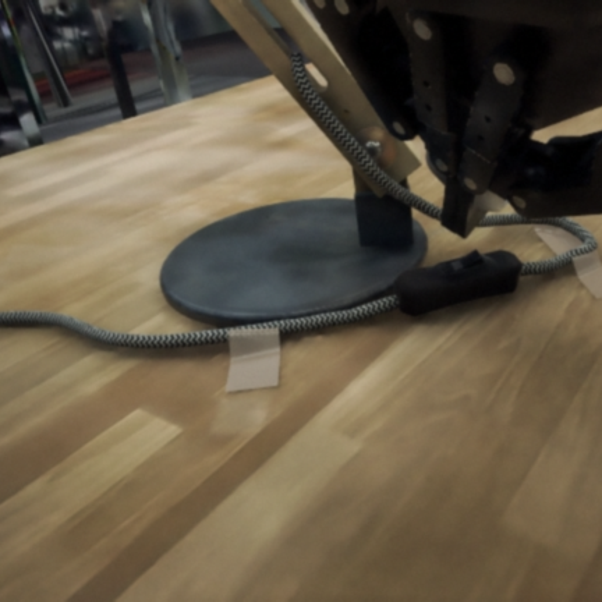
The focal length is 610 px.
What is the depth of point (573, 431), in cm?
20.9
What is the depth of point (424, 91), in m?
0.175
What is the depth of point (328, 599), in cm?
16.3
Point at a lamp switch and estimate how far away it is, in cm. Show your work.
Location: (500, 279)
Endpoints: (396, 295), (522, 264)
Size in pixels = √((522 − 396)² + (295 − 264)²) = 130 px
Physical size ≈ 6.2 cm
Distance from the camera = focal length × physical size / size in pixels = 610 × 6.2 / 130 = 29.1 cm
